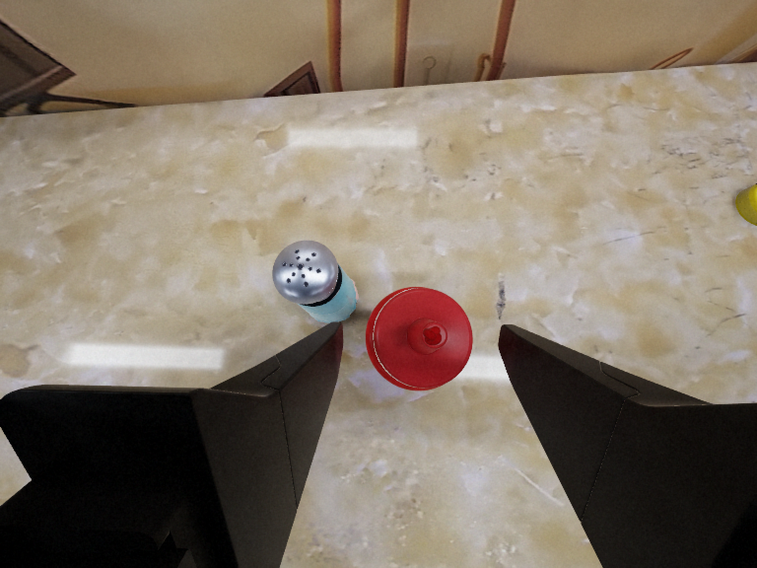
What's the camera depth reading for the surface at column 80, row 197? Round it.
Around 28 centimetres
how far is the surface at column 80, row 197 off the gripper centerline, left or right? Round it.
Left: 32 centimetres
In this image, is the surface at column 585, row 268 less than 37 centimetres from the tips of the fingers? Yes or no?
Yes
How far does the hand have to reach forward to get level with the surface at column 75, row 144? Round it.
Around 21 centimetres
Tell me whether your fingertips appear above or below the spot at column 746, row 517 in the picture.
Above
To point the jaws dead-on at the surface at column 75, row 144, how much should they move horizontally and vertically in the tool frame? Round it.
Left: 34 centimetres / up: 9 centimetres
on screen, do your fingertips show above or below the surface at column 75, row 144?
Below
